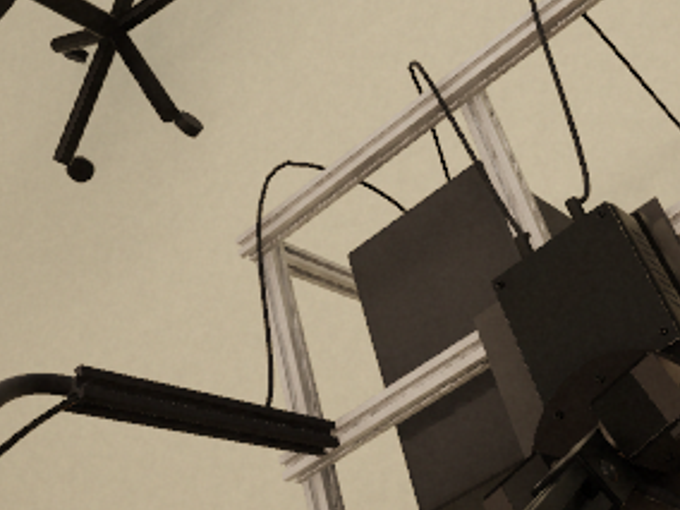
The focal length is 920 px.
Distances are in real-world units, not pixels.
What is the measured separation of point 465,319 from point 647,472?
324 millimetres

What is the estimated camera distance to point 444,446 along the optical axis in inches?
27.84

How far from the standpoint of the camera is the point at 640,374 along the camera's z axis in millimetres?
376

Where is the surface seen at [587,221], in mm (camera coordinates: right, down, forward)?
(143, -19, 509)

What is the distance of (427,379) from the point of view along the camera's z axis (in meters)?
0.653

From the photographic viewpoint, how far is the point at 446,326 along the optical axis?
73.8 centimetres

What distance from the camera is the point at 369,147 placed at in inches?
30.04

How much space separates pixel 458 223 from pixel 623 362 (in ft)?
1.113

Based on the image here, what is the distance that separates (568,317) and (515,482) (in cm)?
12.7

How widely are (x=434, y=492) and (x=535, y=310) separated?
0.787ft

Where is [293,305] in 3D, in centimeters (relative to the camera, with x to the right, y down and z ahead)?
(-3.7, 4.3, 81.1)

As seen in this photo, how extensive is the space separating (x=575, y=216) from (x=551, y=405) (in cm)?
12.9

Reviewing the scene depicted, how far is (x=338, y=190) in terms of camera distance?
30.97 inches

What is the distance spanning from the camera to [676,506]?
38.9cm

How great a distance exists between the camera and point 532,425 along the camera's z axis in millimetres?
567

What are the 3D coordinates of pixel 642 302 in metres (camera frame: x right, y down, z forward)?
(0.161, 0.026, 0.471)

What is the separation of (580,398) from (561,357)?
0.054 meters

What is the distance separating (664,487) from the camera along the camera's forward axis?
1.321 ft
